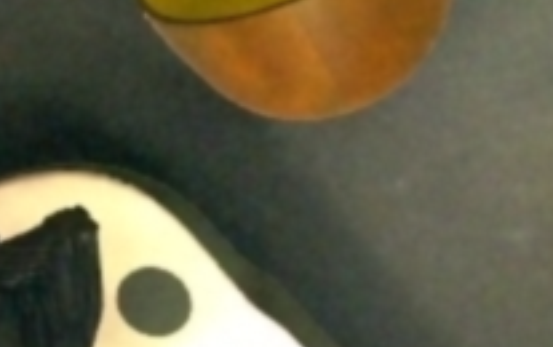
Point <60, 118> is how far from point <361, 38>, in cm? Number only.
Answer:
7.6
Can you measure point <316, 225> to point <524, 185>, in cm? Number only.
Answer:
4.1
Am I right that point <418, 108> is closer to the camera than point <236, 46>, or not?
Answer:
no
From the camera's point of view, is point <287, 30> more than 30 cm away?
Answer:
no
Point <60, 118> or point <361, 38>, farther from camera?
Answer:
point <60, 118>
